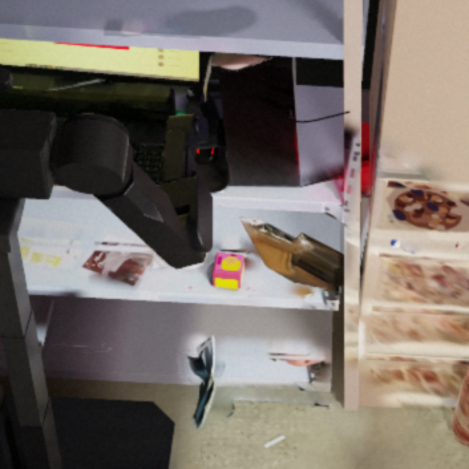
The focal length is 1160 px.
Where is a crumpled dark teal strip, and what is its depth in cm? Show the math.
Position in the image: (206, 399)
Opposite edges: (202, 426), (207, 337)
Span in the image = √((207 - 202)² + (426 - 337)²) = 89 px
Actual span ≈ 24.1 cm
Depth = focal length · actual span / span in the image = 1160 · 24.1 / 89 = 314.1 cm
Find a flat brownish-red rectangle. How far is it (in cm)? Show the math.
Position in the image: (117, 258)
Opposite edges: (95, 248), (148, 269)
Span in the image = √((148 - 95)² + (269 - 248)²) = 57 px
Actual span ≈ 15.5 cm
Depth = focal length · actual span / span in the image = 1160 · 15.5 / 57 = 315.4 cm
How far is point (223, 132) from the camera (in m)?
2.687
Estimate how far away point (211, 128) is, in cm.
267.0
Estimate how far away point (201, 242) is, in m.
2.356
